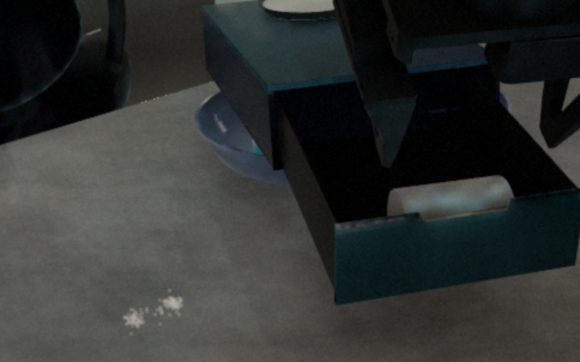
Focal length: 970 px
From the viewpoint of this shot, is the surface at <318, 183> under 25 centimetres away? No.
Camera-to-surface at <360, 242> range? [cm] Tell me briefly. Approximately 47.2 centimetres.
What's the camera's distance to the surface at <29, 46>? [cm] Tell me briefly. 170.5 centimetres.
